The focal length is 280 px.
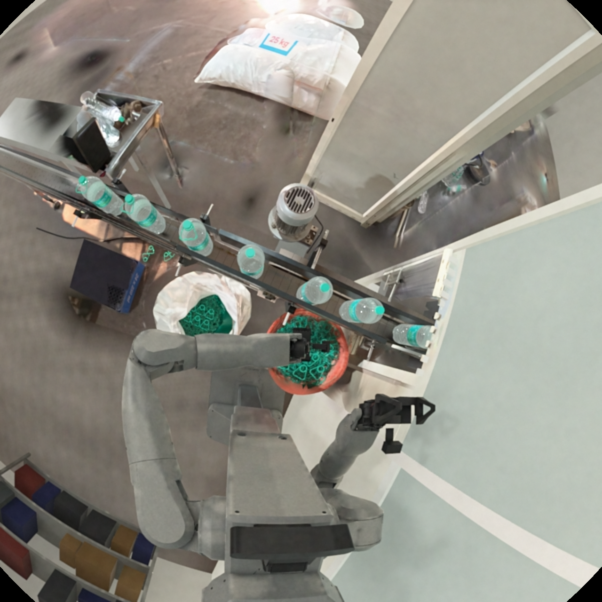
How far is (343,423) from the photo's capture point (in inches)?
29.39

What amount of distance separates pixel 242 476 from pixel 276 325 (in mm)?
729

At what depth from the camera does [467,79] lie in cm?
70.7

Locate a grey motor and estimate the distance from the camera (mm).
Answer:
(303, 209), 947 mm

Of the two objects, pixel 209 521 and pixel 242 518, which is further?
pixel 209 521

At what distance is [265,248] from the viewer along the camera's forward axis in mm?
1030

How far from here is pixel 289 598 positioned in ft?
0.895

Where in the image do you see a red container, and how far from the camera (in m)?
(294, 387), 1.119 m

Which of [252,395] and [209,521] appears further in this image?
[252,395]

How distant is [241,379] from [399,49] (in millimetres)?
1978

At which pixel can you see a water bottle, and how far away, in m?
(143, 209), 0.841 m

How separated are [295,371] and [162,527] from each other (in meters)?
0.850

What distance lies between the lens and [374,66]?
854 millimetres

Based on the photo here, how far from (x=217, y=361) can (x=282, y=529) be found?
1.552ft

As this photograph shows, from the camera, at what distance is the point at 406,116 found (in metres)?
1.062

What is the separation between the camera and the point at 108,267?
1.721 metres

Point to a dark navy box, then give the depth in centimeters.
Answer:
[101,276], 170.2 centimeters

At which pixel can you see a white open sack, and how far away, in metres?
(179, 305), 1.464 metres

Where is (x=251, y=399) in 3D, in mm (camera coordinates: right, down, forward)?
(-266, 527, 1402)

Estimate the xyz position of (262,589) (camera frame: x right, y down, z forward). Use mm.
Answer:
(-67, 501, 290)

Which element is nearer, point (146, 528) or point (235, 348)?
point (146, 528)

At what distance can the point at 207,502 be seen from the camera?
442 millimetres
